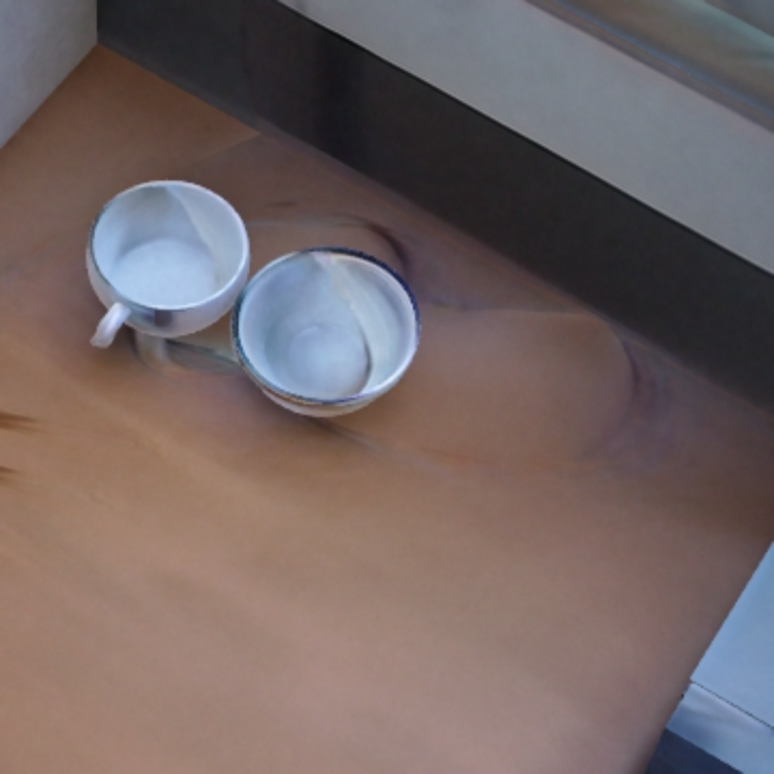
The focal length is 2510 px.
Input: How wide is the white teacup from the gripper's point of view?
Output: Side to side, the width of the white teacup is about 0.3 ft.
Input: how wide would u say the bowl located at <340, 349> is
Output: The bowl located at <340, 349> measures 0.4 ft across.
Input: Checking: how far is the white teacup located at <181, 244> from the bowl located at <340, 349>?
Output: A string stretched from the white teacup located at <181, 244> to the bowl located at <340, 349> would measure 0.5 ft.
Input: How far is the bowl located at <340, 349> from where the picture was taken?
Output: From the lens, the bowl located at <340, 349> is about 5.4 ft away.
